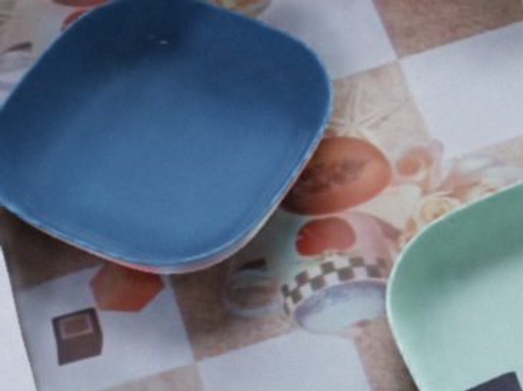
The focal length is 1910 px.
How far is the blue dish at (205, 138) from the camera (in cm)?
90.2
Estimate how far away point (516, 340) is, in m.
0.813
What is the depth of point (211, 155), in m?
0.880
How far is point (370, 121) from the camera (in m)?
0.888
